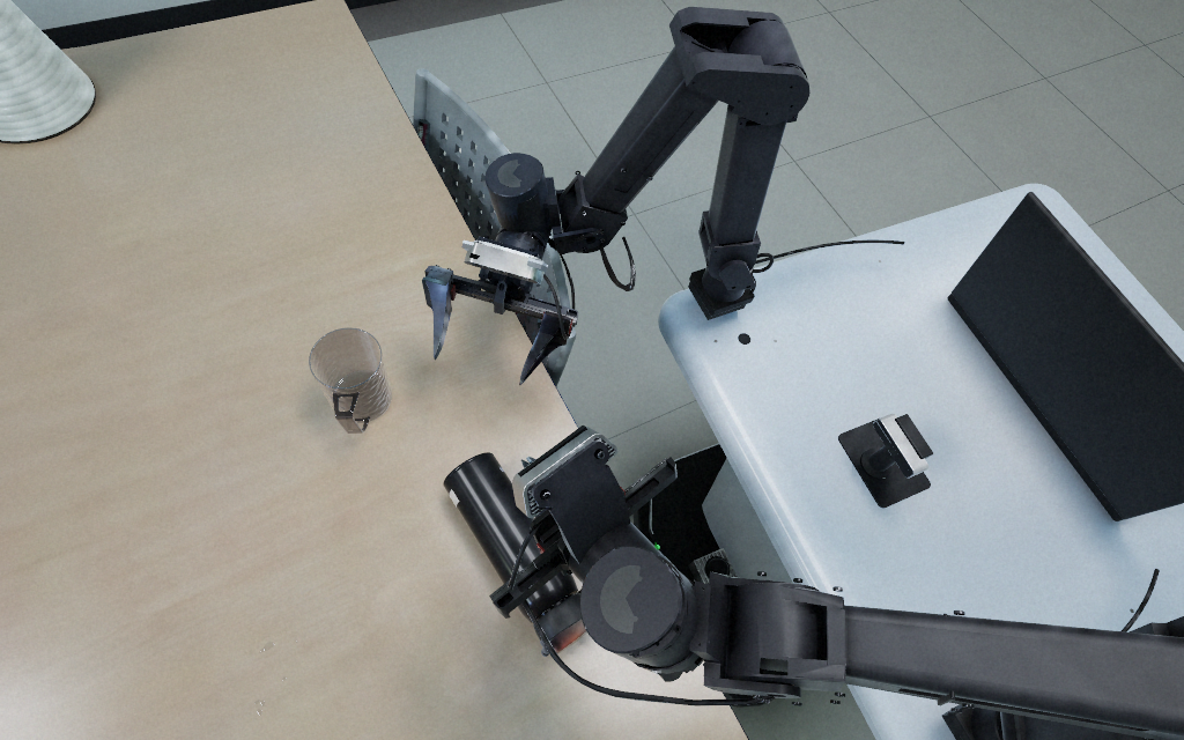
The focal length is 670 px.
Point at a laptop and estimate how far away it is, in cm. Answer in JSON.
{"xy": [1111, 391], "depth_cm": 81.0}
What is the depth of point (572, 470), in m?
0.442
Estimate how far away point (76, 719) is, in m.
0.639
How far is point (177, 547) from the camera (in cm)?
72.1
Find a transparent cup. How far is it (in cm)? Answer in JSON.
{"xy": [357, 372], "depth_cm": 83.4}
